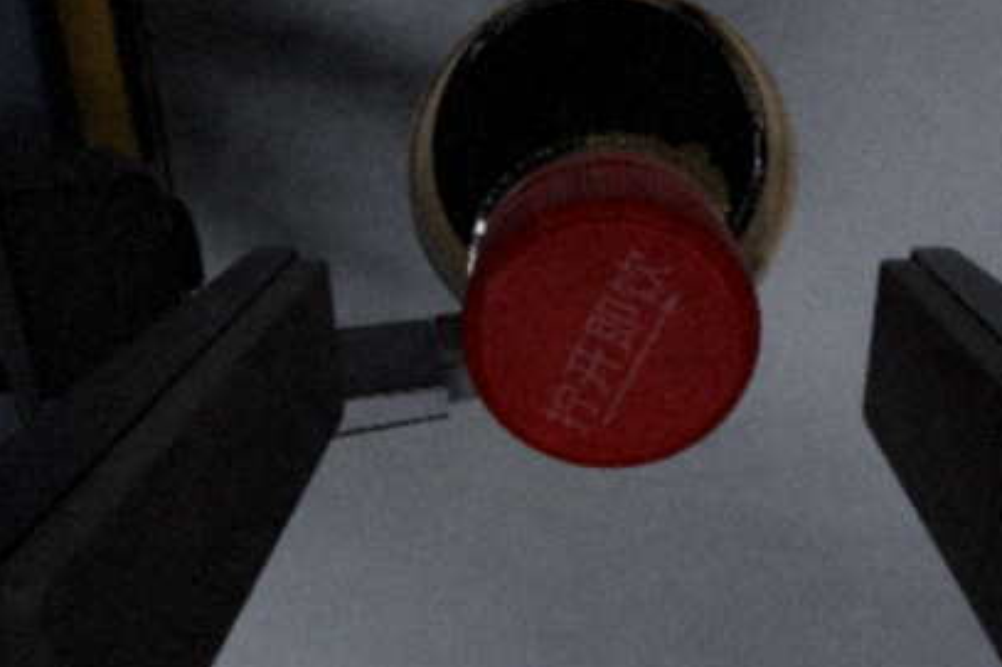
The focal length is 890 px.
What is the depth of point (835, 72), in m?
0.235
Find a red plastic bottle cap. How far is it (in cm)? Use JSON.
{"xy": [569, 274], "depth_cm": 8.2}
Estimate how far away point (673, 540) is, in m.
0.287
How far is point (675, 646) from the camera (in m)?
0.302
